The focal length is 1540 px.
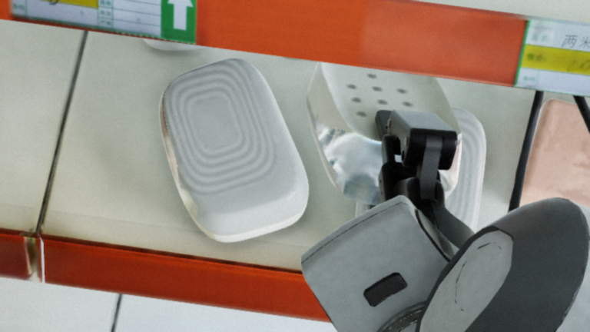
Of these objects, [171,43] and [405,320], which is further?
[171,43]

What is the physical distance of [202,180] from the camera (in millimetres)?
1090

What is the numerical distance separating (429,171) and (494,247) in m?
0.18

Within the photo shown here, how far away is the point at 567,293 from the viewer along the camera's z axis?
0.64 metres

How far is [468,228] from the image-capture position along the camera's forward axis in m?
0.83

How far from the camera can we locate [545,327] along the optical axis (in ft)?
2.09

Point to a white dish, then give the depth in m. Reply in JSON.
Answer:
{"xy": [231, 154], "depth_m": 1.098}

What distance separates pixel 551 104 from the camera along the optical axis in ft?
3.68

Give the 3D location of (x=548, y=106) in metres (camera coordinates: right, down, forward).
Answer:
(0.185, -0.044, 1.122)

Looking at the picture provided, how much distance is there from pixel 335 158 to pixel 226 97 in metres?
0.20

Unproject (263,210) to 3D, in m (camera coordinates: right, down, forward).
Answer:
(-0.022, 0.031, 1.083)

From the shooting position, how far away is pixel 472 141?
110.1cm

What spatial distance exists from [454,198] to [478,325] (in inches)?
17.13

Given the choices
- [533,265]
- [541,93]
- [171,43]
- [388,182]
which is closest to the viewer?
[533,265]

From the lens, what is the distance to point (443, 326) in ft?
2.22

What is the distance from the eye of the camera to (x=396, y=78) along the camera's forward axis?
3.283 feet

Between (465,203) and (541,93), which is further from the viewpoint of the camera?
(465,203)

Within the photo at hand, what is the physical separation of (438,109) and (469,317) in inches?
12.85
